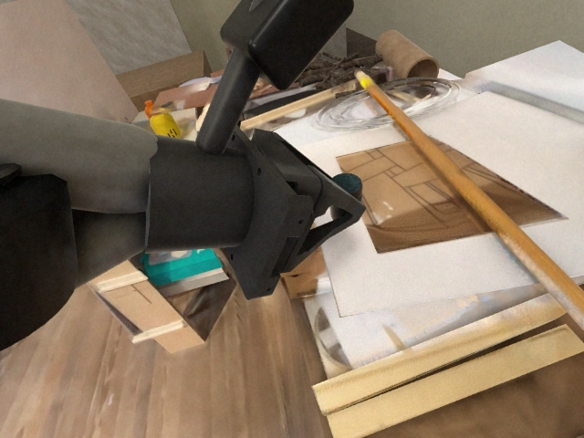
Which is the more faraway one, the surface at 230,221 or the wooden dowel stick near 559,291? wooden dowel stick near 559,291
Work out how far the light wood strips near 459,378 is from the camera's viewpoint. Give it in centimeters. 23
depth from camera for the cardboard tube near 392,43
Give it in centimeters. 59
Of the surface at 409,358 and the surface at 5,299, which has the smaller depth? surface at 5,299
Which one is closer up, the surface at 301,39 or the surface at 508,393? surface at 301,39
